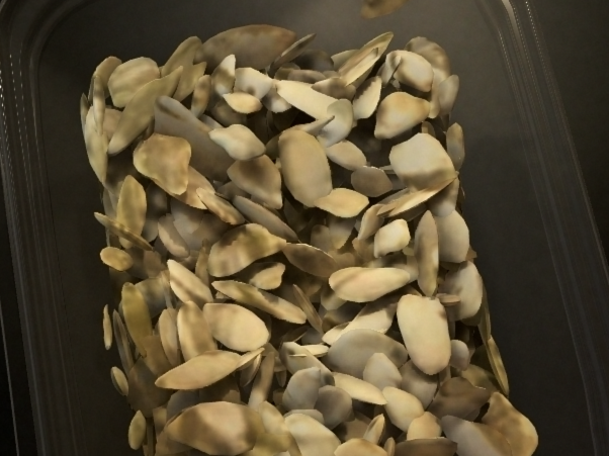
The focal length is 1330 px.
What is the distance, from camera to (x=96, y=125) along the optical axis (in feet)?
1.183

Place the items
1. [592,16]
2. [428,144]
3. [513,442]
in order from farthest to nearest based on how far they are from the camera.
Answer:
[592,16]
[428,144]
[513,442]

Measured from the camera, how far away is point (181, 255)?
1.193ft

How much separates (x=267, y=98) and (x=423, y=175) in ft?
0.157

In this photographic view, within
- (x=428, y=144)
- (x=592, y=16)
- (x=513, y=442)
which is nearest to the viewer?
(x=513, y=442)

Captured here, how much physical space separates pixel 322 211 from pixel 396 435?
0.217 ft

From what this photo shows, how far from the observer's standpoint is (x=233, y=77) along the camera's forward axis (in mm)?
361

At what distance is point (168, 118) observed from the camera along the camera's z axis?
35.9 cm

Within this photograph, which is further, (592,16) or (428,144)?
(592,16)

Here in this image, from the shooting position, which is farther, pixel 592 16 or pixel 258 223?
pixel 592 16

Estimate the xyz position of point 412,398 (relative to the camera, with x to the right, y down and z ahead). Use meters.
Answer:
(0.028, 0.044, 0.343)

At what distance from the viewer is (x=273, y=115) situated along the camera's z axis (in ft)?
1.224

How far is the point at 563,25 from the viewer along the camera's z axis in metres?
0.418

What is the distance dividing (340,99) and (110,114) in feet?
0.207

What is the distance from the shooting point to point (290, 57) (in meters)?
0.373

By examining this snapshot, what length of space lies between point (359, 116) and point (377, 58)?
0.018 m

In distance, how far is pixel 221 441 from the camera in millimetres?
327

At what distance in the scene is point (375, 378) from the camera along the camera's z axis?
34.5 centimetres

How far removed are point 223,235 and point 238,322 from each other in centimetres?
2.8

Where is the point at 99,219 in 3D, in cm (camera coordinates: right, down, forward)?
(-5.5, -0.2, 36.0)

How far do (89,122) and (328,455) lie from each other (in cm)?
11.2

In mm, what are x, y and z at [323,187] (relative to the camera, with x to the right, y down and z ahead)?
(5, -11, 361)
